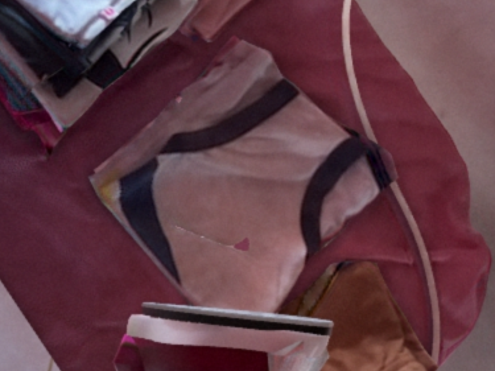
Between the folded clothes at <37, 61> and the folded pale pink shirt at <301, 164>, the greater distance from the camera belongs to the folded pale pink shirt.
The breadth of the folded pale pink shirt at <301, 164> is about 0.18m.
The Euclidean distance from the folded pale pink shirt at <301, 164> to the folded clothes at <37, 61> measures 0.28m.
